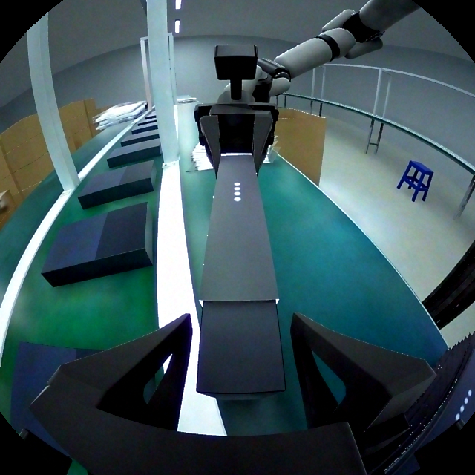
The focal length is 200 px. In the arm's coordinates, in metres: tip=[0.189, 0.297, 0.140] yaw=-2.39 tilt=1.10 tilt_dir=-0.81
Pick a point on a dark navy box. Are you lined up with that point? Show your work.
Dark navy box: at (91, 240)
Where the gripper would land if lowered vertically: (241, 356)
Error right in the image ≈ -0.204 m
Error up in the image ≈ 0.120 m
Image right, in the arm's axes = (cos(yaw), sin(yaw)) = (cos(-2.39), sin(-2.39)) = (-0.731, -0.683)
Image up, in the arm's axes = (-sin(yaw), cos(yaw)) = (0.683, -0.731)
Move = error right * image right + error up * image up = -0.204 * (-0.731, -0.683) + 0.120 * (0.683, -0.731) = (0.231, 0.052) m
Target = tip + move = (0.189, 0.297) + (0.231, 0.052) = (0.420, 0.349) m
Distance to move = sqrt(0.231^2 + 0.052^2) = 0.237 m
Lined up (within 0.02 m)? 0.237 >= 0.02, so no
